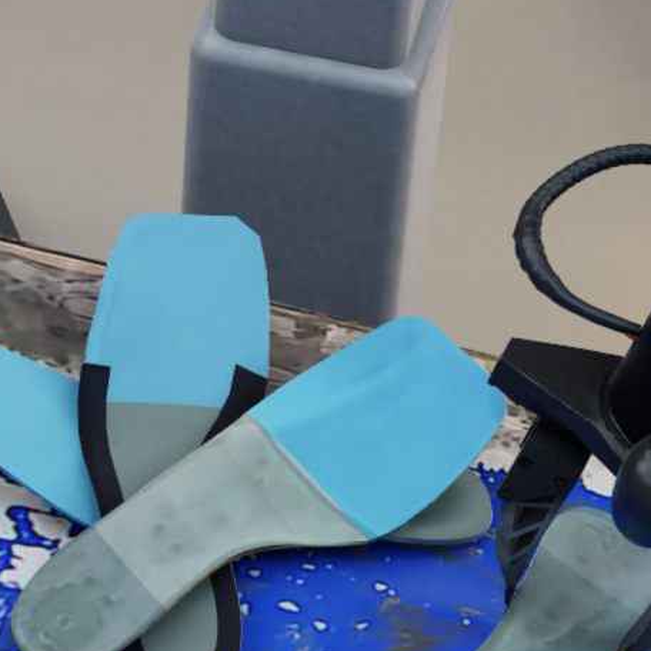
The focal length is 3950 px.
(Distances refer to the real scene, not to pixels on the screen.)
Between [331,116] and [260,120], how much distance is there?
0.126 feet

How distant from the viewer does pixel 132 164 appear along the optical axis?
9.351ft

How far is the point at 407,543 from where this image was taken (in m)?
1.700

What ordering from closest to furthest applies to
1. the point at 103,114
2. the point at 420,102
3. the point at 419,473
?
1. the point at 419,473
2. the point at 420,102
3. the point at 103,114

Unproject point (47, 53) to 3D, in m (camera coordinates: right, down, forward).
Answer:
(-0.206, -0.202, 2.931)

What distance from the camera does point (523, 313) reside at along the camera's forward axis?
9.082ft

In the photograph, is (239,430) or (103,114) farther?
(103,114)

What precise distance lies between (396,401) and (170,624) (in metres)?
0.145

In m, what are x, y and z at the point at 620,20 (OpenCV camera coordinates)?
(0.224, -0.232, 3.003)

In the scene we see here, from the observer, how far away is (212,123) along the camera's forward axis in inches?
79.19

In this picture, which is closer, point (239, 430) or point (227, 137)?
point (239, 430)

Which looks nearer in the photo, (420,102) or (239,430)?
(239,430)

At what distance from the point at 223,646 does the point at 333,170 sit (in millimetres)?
432

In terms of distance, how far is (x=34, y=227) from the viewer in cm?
279.7

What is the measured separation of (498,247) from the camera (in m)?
2.814

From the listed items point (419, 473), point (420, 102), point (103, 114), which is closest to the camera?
point (419, 473)

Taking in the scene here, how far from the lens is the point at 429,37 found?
2.001 m

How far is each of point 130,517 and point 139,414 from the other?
0.075 metres

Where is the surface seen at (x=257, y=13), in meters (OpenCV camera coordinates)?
(-0.034, -0.155, 1.967)

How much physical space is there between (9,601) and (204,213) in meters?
0.430

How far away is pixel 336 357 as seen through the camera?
1.716m

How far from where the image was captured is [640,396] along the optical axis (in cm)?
147.5

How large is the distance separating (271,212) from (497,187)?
0.829m
